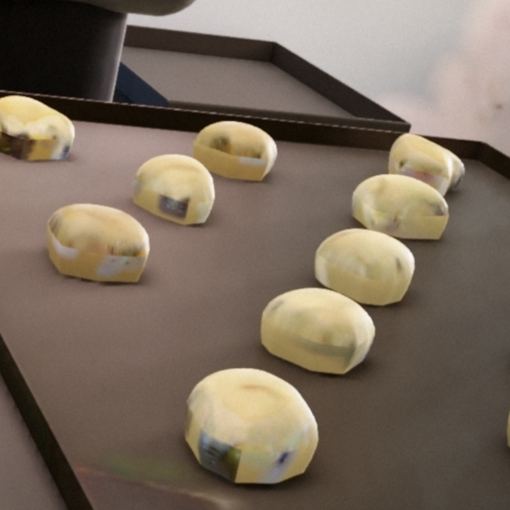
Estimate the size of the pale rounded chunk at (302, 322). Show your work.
Actual span: about 4.2 cm
Edge pixels: (266, 307), (368, 350)
Span in the image = sqrt((368 - 266)^2 + (350 - 307)^2) = 111 px
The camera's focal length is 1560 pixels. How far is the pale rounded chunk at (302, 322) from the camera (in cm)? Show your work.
Distance from the camera = focal length * actual span / span in the image = 1560 * 4.2 / 111 = 59.0 cm
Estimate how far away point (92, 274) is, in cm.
63.1
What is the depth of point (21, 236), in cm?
66.8
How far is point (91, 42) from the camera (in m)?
1.070
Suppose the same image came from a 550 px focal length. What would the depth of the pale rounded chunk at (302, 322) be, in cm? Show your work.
Distance from the camera = focal length * actual span / span in the image = 550 * 4.2 / 111 = 20.8 cm
